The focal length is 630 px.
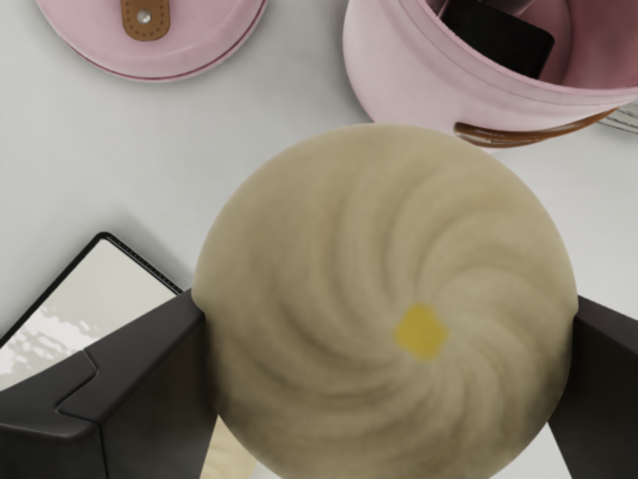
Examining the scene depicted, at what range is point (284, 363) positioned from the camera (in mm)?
80

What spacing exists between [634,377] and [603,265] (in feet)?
0.795

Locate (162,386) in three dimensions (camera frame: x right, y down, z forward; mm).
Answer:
(-18, 17, 74)

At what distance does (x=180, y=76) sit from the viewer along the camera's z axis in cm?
29.0

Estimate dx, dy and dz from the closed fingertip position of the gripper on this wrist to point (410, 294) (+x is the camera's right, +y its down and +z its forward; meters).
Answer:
(0.003, -0.006, -0.033)

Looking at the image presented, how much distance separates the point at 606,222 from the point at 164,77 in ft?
0.713

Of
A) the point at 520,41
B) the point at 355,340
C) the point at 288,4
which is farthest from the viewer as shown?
the point at 288,4

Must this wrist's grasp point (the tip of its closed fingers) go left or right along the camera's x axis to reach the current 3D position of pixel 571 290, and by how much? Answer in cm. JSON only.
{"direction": "right", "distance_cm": 2.8}

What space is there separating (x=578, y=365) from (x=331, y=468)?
0.123 ft

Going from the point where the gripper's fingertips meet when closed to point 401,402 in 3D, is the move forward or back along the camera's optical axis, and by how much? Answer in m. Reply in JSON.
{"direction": "back", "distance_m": 0.033}

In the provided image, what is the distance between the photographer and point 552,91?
142 mm

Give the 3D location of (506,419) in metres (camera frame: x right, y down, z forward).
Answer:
(0.025, 0.024, 0.083)

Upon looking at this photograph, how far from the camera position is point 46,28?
0.967 feet

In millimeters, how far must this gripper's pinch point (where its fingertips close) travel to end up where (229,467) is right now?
174

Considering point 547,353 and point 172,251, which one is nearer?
point 547,353

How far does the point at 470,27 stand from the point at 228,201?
156 millimetres

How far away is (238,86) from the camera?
0.295m

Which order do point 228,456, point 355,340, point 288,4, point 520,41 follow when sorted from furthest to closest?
point 288,4, point 228,456, point 520,41, point 355,340

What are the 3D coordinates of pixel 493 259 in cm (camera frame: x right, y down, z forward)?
(2.2, 0.3, 8.1)

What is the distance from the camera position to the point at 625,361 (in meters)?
0.078

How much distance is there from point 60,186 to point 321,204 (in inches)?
9.82

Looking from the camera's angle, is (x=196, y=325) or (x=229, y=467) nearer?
(x=196, y=325)

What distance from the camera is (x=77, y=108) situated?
29.7 cm

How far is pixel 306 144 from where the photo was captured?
0.094 metres

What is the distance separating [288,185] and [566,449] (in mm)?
56

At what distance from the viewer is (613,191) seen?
296 millimetres

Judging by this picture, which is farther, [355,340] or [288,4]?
[288,4]
